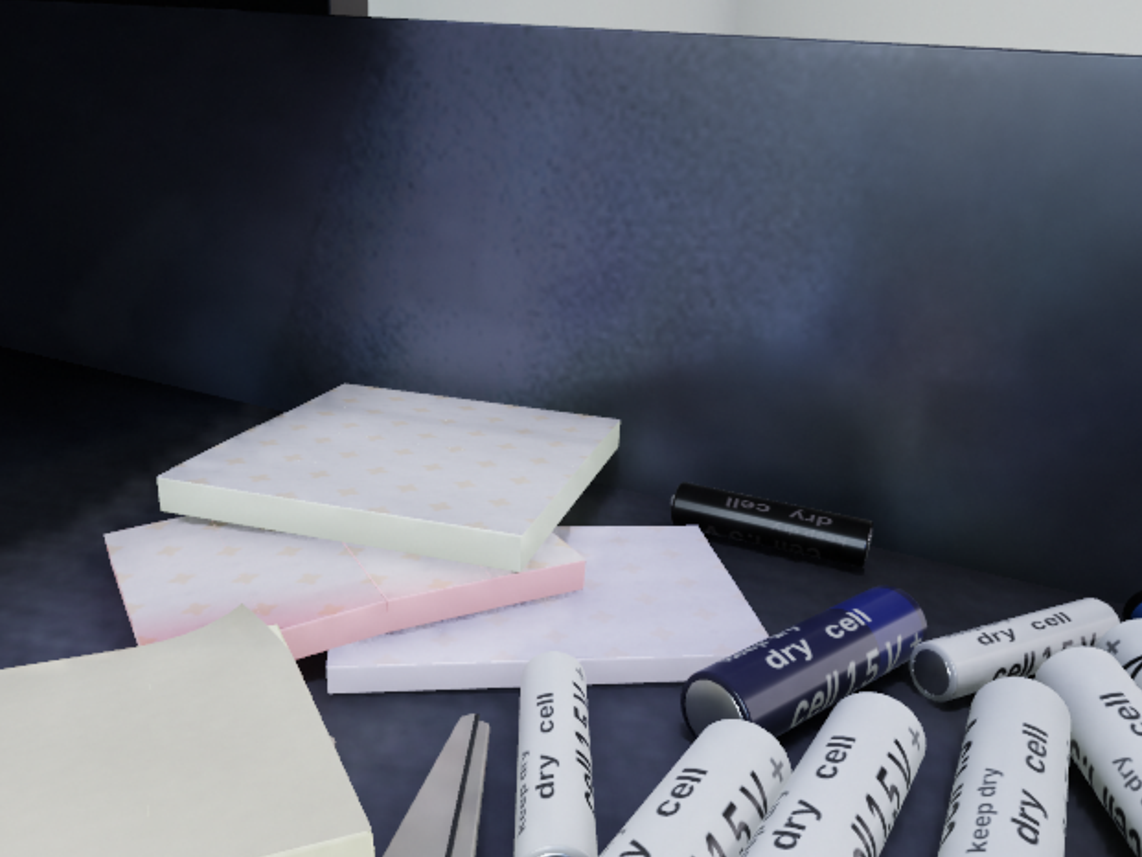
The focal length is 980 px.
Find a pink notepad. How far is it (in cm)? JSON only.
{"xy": [199, 569], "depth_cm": 17.3}
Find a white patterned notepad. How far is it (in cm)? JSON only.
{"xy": [326, 480], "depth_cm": 19.1}
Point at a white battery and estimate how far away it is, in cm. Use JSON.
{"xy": [742, 775], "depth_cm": 12.5}
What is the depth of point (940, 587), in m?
0.207
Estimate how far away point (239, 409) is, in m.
0.282
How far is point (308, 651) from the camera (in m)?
0.158
